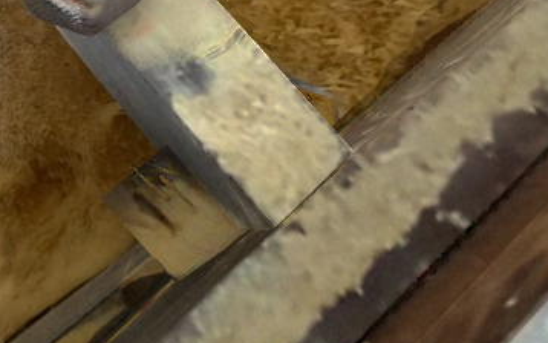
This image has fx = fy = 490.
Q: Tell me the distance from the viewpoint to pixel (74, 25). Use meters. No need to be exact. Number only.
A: 0.14
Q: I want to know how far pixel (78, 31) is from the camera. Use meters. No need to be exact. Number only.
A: 0.15
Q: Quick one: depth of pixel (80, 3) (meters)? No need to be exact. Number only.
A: 0.12
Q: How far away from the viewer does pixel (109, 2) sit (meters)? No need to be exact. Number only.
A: 0.13
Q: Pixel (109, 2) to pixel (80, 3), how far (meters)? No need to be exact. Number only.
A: 0.01
